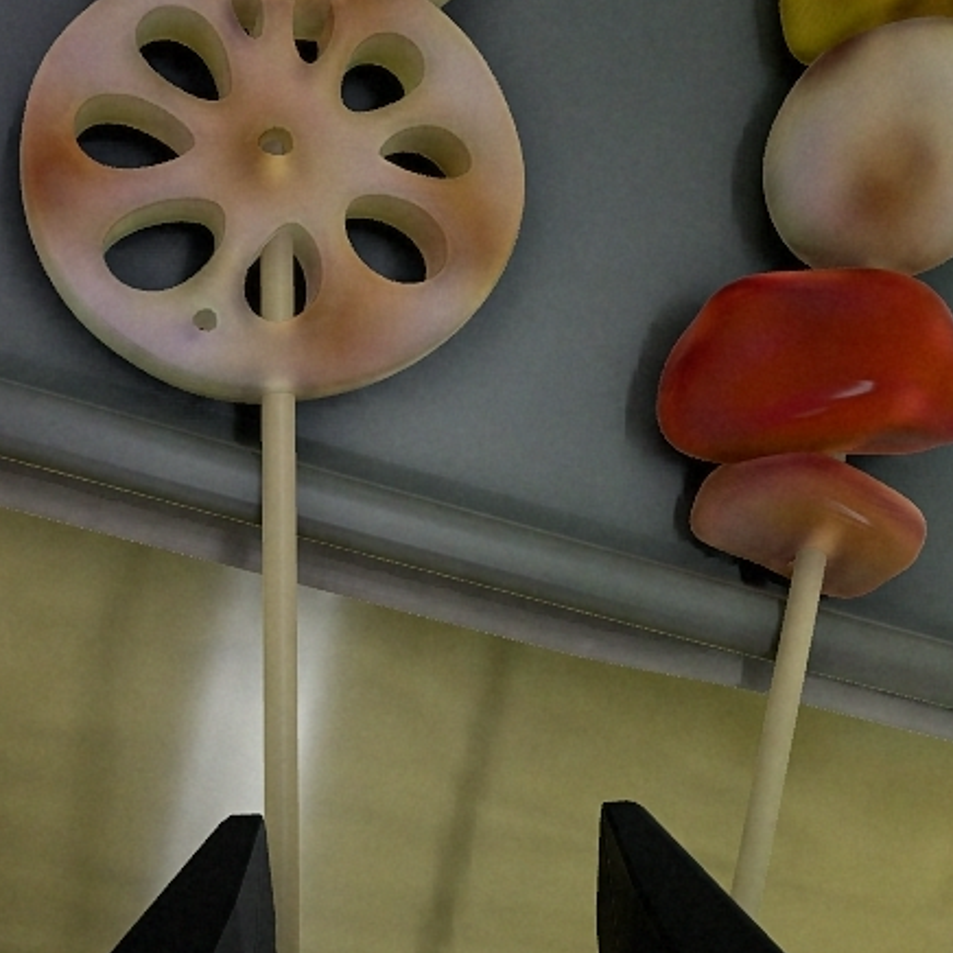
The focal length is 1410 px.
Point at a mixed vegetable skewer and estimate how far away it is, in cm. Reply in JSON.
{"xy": [787, 370], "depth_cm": 16.2}
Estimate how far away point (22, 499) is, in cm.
16.2
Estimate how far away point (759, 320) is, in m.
0.165
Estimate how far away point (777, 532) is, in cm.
17.0
